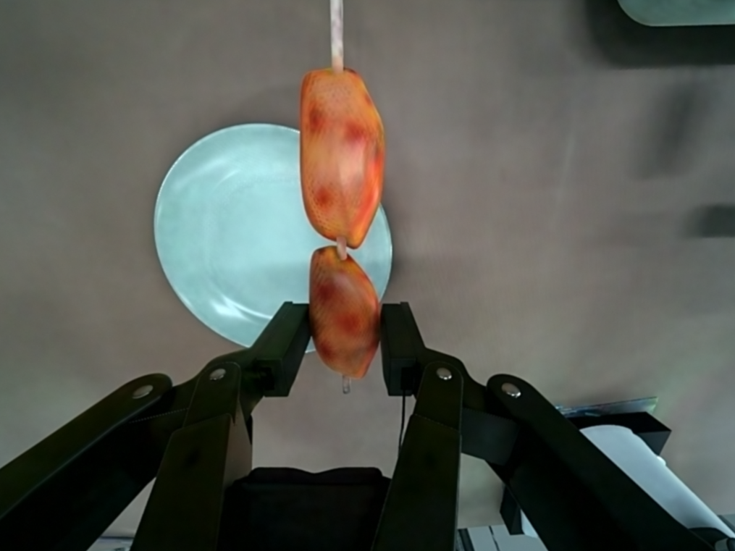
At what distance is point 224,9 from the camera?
15.8cm

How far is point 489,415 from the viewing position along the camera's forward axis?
0.063m

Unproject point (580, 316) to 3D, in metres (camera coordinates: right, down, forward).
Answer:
(0.238, 0.046, 0.246)

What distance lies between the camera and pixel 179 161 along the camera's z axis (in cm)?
16.5

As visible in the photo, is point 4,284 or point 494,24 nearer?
point 494,24

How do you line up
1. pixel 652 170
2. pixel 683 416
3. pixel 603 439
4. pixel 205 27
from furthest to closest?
pixel 683 416 → pixel 603 439 → pixel 652 170 → pixel 205 27

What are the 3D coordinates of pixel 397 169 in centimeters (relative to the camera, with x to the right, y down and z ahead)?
(2.7, -9.2, 19.4)

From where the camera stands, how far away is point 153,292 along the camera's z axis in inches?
8.82

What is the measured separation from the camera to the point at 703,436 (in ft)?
1.031

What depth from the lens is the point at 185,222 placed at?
0.621ft

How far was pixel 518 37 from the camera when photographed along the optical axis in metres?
0.168

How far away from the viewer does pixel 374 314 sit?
4.35 inches

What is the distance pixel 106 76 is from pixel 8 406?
402 millimetres

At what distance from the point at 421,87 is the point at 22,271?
407 mm

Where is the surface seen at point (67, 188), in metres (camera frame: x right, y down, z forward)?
(-0.260, -0.075, 0.192)

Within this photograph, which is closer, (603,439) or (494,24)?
(494,24)

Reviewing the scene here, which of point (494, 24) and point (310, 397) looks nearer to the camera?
point (494, 24)

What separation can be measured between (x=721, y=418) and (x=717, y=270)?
245 mm

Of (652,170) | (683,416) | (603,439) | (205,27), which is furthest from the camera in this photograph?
(683,416)

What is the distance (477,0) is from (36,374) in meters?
0.563

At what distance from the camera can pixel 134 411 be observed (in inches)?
2.35

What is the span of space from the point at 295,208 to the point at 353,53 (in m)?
0.125

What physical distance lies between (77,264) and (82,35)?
0.187 m
